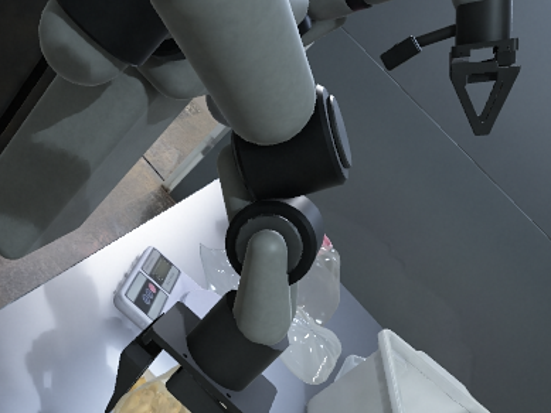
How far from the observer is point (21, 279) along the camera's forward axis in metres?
1.905

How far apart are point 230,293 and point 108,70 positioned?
201 millimetres

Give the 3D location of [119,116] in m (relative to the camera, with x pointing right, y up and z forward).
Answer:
(-0.149, 0.087, 0.598)

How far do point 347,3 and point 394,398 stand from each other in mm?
553

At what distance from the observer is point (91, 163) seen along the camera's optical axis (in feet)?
2.044

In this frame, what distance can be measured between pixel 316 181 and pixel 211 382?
15.2cm

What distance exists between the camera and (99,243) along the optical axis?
236.1 cm

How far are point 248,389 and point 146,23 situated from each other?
278mm

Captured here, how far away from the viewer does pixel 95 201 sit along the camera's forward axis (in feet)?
2.485

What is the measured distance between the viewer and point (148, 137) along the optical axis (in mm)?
708

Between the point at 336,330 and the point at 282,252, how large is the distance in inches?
34.44

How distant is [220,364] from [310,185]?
0.133 meters

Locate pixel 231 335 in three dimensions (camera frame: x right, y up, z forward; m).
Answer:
(-0.029, -0.087, 0.422)

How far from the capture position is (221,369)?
1.398ft

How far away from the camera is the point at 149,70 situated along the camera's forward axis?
56.6 cm

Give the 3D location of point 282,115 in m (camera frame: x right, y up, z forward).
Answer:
(0.002, 0.049, 0.364)

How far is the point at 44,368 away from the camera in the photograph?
62.4cm

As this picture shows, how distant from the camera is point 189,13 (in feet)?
0.990
